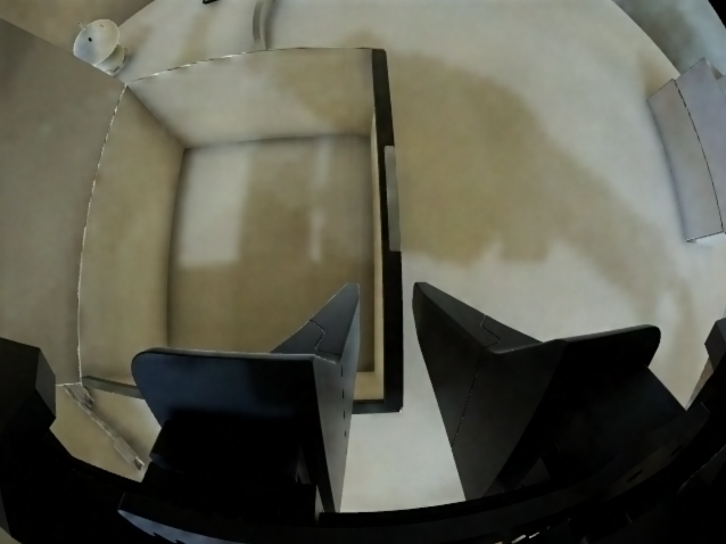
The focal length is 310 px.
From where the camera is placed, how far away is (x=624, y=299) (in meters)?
0.185

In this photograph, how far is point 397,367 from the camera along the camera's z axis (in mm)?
97

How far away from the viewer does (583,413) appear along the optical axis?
35 millimetres

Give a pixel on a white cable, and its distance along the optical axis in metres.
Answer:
(129, 455), 0.142 metres

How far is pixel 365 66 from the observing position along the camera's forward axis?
12.5cm

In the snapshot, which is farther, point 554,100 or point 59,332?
point 554,100

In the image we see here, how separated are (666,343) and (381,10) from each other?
1.290 feet

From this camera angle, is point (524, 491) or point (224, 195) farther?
point (224, 195)

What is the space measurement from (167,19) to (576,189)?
1.361 ft

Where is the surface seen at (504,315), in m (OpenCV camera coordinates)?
(0.088, 0.027, 0.179)

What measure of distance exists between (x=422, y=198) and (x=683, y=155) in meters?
0.302

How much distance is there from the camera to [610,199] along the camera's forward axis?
0.195 meters

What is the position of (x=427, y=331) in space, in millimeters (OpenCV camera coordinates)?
(20, 18, 93)

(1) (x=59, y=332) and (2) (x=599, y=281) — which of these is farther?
(2) (x=599, y=281)

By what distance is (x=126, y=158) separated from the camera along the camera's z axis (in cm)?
12.2

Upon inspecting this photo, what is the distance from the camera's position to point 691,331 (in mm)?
185

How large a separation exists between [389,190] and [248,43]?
213 millimetres

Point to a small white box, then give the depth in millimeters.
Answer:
[683,151], 181 millimeters

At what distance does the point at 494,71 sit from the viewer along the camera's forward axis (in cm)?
20.3
